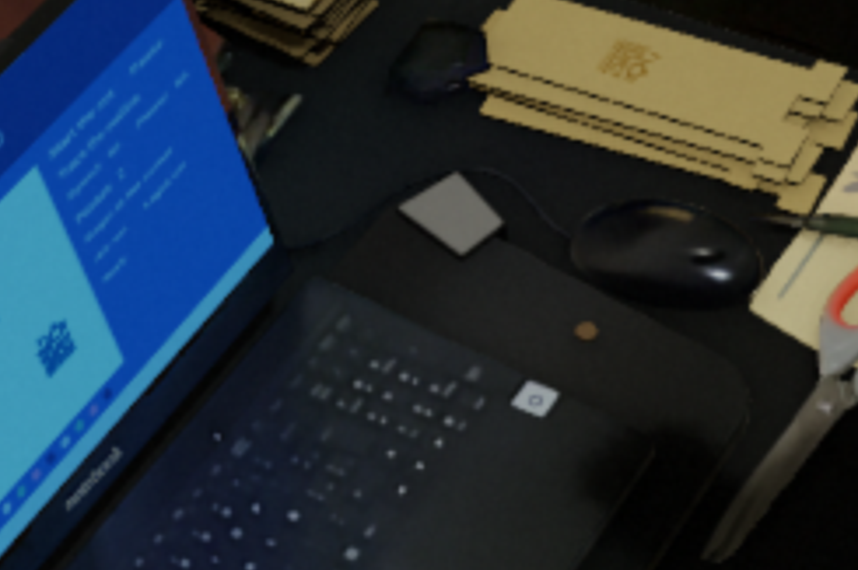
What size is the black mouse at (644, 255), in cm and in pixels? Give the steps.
Physical span ≈ 10.6 cm
Opposite edges: (570, 255), (759, 255)
Span in the image = 759 − 570 = 189 px
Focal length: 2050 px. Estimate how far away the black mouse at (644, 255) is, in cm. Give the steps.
Depth = focal length × physical span / span in the image = 2050 × 10.6 / 189 = 115.0 cm
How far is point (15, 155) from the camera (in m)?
1.03
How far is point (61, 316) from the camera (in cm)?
107.3
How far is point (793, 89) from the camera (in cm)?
125.4
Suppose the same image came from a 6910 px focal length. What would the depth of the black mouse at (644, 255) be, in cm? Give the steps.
Depth = focal length × physical span / span in the image = 6910 × 10.6 / 189 = 387.5 cm
